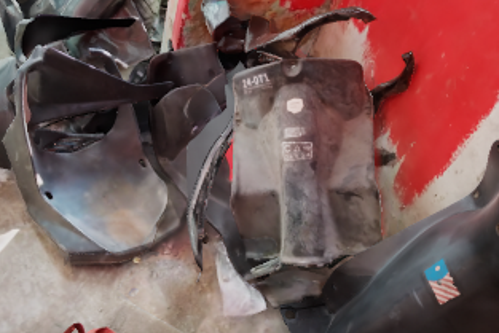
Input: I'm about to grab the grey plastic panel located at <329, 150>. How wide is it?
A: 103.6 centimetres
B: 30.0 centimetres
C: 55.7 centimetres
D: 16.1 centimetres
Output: B
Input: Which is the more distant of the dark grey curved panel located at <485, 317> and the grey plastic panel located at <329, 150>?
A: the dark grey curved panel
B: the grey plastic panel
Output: B
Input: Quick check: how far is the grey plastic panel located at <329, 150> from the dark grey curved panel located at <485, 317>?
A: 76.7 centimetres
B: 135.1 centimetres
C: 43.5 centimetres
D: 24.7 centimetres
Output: C
